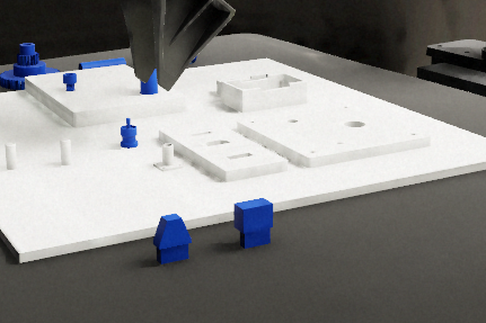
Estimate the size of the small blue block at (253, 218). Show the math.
Real size ~ 2.8 cm
Edges: (253, 199), (253, 246)
Apparent size = 246 - 199 = 47 px
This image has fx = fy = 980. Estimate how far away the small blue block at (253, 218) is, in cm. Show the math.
Depth = focal length * real size / apparent size = 980 * 2.8 / 47 = 58.4 cm
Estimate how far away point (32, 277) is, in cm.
55.0
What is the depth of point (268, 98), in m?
0.86
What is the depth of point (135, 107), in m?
0.84
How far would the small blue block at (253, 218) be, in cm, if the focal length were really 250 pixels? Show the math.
Depth = focal length * real size / apparent size = 250 * 2.8 / 47 = 14.9 cm
